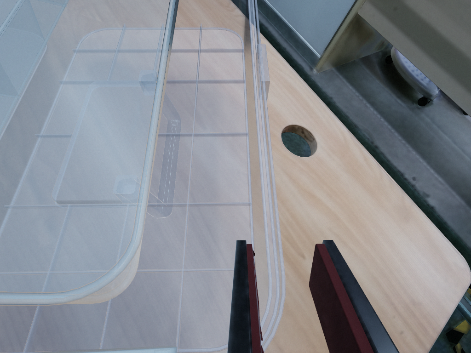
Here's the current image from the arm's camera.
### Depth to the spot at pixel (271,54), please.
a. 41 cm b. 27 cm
a

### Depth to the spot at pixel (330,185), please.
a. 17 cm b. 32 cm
b

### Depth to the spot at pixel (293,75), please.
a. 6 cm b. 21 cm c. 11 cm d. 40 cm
d

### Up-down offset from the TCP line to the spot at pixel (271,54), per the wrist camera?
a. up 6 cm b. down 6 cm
a

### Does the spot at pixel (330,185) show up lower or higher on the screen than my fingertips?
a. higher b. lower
a

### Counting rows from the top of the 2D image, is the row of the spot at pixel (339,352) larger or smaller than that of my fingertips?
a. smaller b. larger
b

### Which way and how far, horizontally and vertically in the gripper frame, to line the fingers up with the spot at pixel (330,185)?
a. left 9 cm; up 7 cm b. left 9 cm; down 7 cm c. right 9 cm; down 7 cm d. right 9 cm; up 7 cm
c

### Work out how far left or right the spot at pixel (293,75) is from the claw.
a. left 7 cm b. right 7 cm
b

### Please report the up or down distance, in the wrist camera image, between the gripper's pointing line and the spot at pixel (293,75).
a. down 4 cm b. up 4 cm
b

